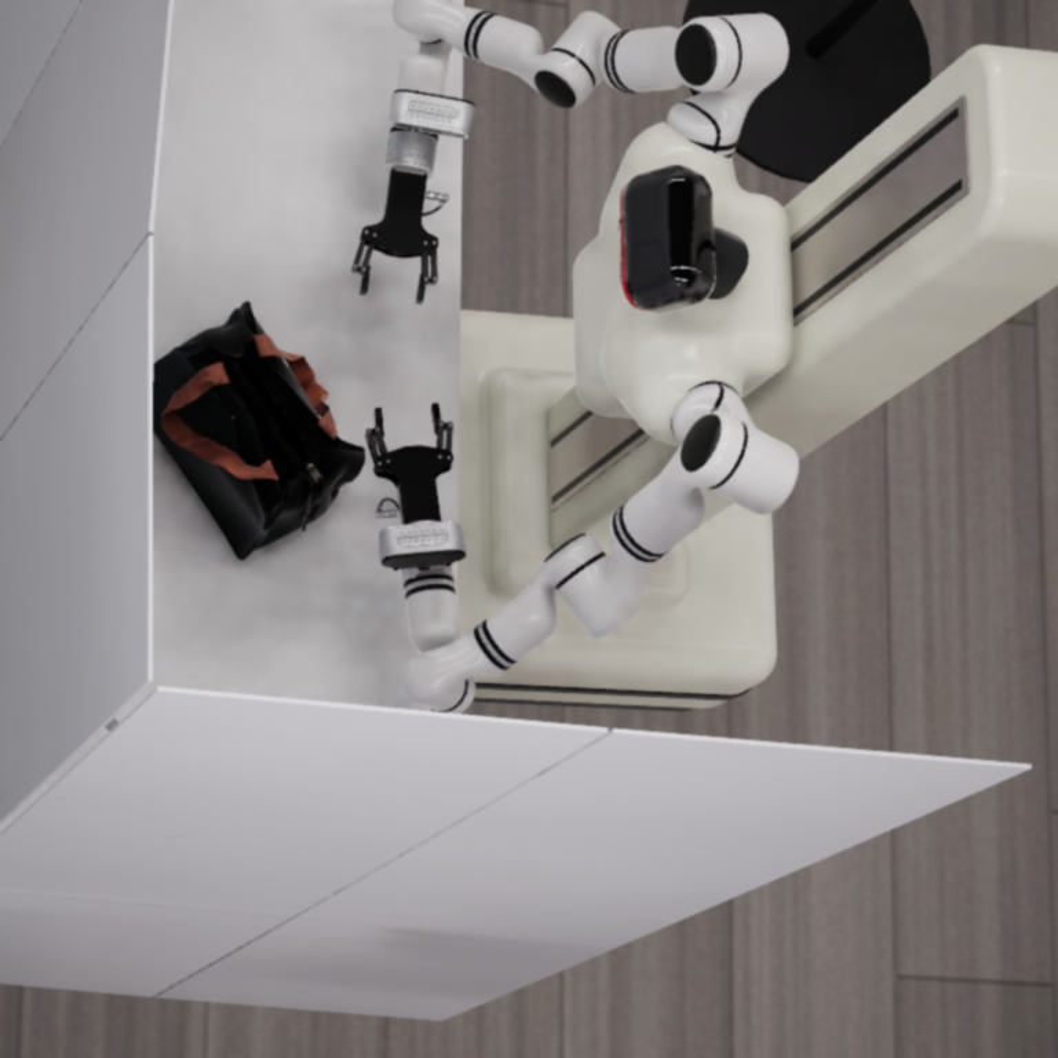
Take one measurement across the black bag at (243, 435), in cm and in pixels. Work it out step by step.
True size: about 19.2 cm
Edge pixels: (184, 476), (319, 385)
Size in pixels = sqrt((319 - 184)^2 + (476 - 385)^2) = 163 px
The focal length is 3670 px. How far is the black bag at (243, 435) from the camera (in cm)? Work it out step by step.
Depth = focal length * true size / size in pixels = 3670 * 19.2 / 163 = 432.3 cm
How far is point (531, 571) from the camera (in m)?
4.810
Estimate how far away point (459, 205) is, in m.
4.473
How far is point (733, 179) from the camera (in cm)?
406.0
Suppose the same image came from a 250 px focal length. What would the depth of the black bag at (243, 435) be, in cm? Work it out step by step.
Depth = focal length * true size / size in pixels = 250 * 19.2 / 163 = 29.4 cm
